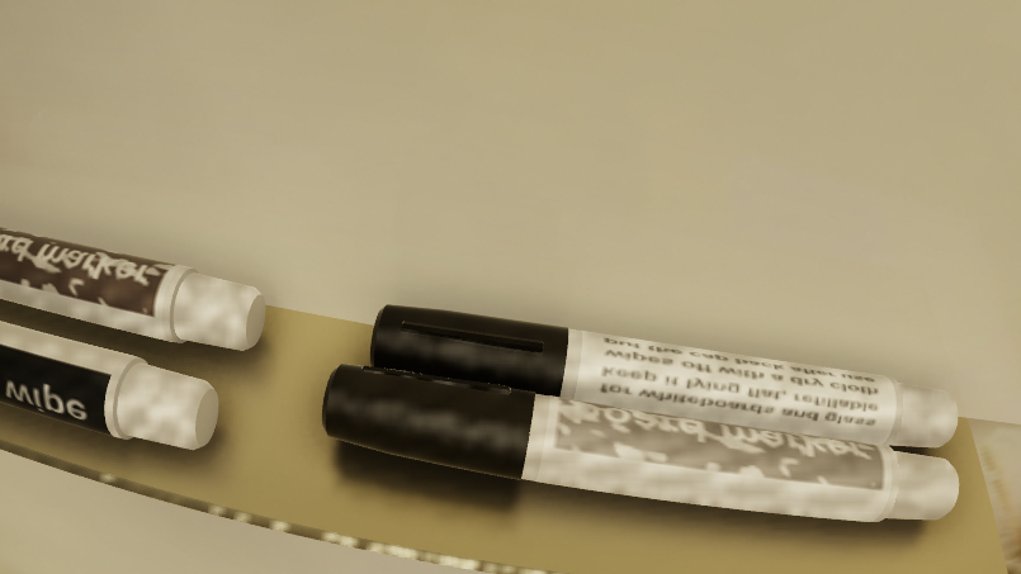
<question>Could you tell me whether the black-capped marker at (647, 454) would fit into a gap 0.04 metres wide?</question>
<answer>Yes.</answer>
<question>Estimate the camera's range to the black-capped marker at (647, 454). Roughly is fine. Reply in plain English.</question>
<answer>Maybe 0.14 metres.</answer>
